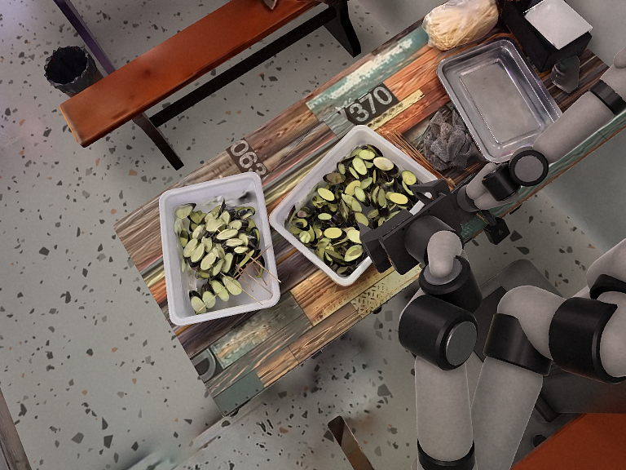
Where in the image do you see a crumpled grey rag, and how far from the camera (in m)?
(453,149), 1.164 m

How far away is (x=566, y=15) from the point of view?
120.8 cm

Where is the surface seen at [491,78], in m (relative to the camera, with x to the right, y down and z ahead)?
(0.439, -0.383, 1.253)

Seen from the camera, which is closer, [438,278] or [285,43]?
[438,278]

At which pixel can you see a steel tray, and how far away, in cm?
(497,112), 122.3 cm

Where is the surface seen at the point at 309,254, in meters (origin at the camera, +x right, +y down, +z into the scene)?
(-0.008, 0.041, 1.091)

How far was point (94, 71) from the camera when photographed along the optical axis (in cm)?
207.7

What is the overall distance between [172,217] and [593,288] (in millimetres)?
884

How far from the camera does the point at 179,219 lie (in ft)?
4.032

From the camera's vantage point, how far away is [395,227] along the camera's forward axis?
0.636 metres

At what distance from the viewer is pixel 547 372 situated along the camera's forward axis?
0.679m

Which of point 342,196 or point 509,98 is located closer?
point 342,196

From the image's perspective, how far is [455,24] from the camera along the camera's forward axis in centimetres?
125.2

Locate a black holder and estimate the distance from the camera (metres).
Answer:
[539, 46], 1.205 metres

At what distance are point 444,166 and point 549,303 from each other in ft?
1.878

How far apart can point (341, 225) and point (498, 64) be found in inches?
22.38

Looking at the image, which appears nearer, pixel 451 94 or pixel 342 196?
pixel 342 196

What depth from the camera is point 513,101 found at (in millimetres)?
1227

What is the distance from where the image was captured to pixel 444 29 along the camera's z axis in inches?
49.69

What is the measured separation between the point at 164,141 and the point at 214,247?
3.344ft
